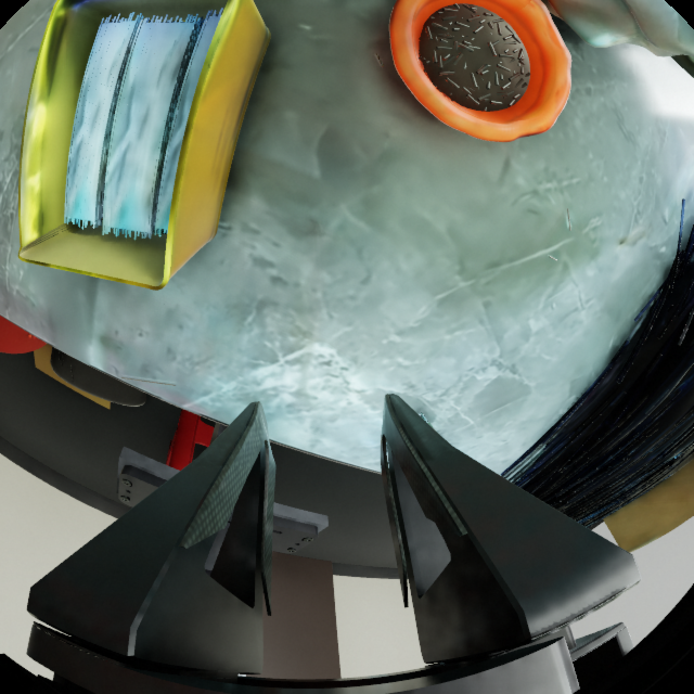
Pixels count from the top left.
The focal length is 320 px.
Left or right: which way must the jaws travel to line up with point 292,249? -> left
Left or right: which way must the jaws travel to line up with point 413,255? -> right
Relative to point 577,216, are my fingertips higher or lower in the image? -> lower
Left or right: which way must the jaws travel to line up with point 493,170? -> right
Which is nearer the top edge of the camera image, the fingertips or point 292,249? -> point 292,249
